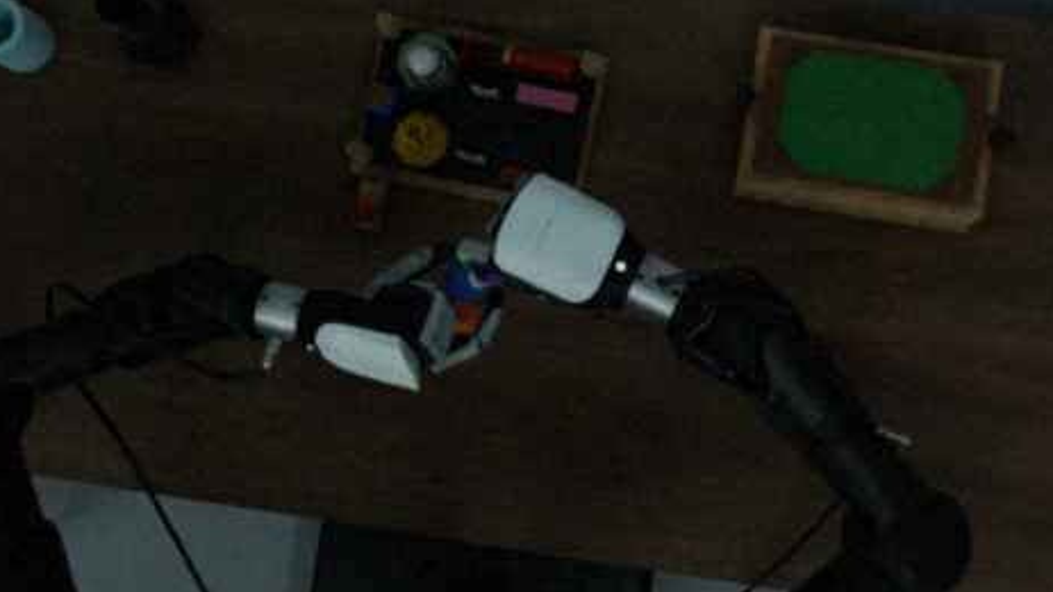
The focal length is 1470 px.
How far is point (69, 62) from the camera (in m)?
1.546
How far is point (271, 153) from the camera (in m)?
1.517
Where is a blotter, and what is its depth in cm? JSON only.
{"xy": [847, 105], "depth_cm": 140.6}
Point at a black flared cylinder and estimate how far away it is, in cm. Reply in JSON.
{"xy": [153, 19], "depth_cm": 145.3}
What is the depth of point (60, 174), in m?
1.529
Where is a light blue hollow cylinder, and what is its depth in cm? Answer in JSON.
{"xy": [28, 42], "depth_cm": 149.1}
